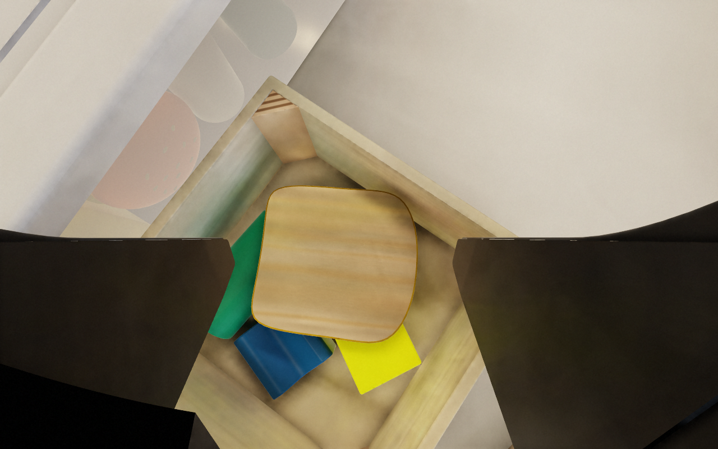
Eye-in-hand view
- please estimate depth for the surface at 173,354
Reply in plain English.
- Roughly 9 centimeters.
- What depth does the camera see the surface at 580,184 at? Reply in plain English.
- Its depth is about 20 centimeters.
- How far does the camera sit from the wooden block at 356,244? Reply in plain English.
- 15 centimeters or so.
